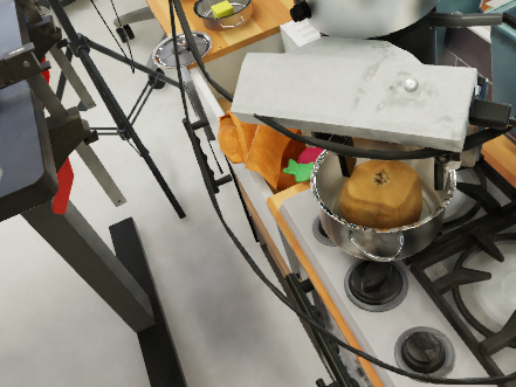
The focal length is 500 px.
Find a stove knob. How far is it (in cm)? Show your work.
Location: (365, 287)
Edge pixels: (348, 280), (402, 286)
Size in pixels = sqrt((402 - 348)^2 + (286 - 280)^2) = 54 px
True size: about 5.0 cm
Distance from the camera = focal length * true size / size in pixels = 500 * 5.0 / 54 = 46.3 cm
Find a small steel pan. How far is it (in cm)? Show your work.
Location: (232, 21)
Edge pixels: (193, 7), (251, 7)
Size in pixels = 251 - 193 = 58 px
True size: about 9.9 cm
Distance from the camera = focal length * true size / size in pixels = 500 * 9.9 / 58 = 85.3 cm
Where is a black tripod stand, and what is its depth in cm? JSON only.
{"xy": [81, 49], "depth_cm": 122.8}
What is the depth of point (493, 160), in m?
0.557
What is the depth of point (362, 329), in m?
0.448
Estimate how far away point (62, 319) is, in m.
1.230
